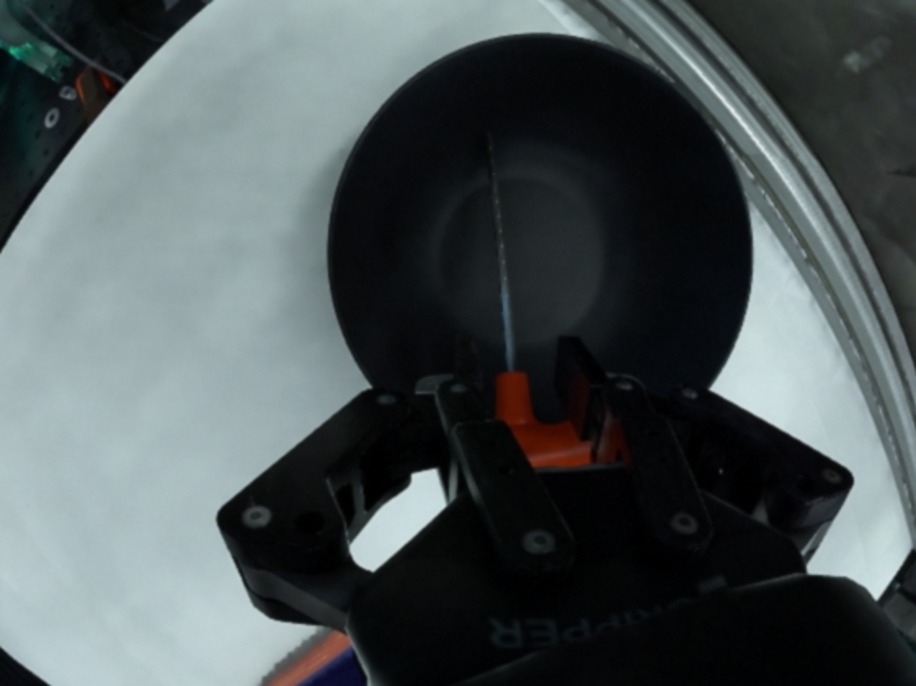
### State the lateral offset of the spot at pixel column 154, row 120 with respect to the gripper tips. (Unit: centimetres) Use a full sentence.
To be in line with the spot at pixel column 154, row 120, the fingertips should slide 18.2 centimetres left.

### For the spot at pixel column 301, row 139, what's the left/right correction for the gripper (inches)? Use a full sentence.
I need to move sideways to line up with the spot at pixel column 301, row 139, and the move is 3.9 inches left.

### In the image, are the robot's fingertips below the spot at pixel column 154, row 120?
Yes.

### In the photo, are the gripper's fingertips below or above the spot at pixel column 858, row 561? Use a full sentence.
The gripper's fingertips appear above the spot at pixel column 858, row 561 in the photo.

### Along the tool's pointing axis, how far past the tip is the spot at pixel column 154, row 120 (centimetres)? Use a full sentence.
The fingertips would draw even with the spot at pixel column 154, row 120 after a forward move of 7.1 centimetres.

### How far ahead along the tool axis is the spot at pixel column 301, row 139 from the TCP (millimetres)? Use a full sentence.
Looking down the gripper's axis, the fingertips are behind the spot at pixel column 301, row 139 by 84 millimetres.

